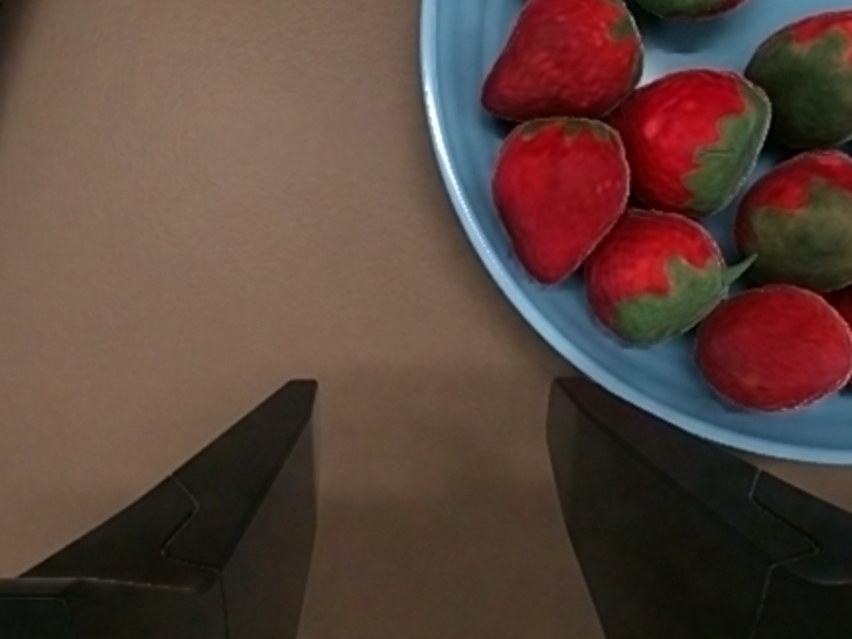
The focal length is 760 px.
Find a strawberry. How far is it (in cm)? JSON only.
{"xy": [632, 279], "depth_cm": 17.2}
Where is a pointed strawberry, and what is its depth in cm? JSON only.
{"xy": [598, 52], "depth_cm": 16.8}
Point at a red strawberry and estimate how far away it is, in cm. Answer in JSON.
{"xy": [791, 371], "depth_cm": 16.5}
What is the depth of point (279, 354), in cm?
21.8
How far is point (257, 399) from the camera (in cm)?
22.0
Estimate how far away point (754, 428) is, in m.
0.18
